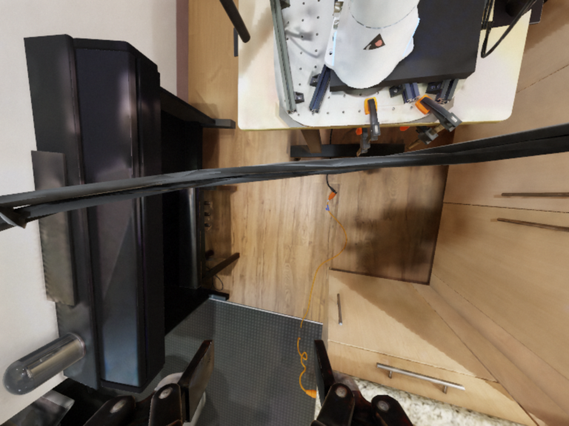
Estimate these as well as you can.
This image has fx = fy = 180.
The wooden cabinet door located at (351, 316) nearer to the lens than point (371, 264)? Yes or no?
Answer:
yes
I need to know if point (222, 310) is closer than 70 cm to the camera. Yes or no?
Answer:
no
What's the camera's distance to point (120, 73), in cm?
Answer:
63.5
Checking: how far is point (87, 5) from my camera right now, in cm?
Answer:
82.1
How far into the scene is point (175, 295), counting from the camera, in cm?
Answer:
140.4
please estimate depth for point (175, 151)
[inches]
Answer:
50.1
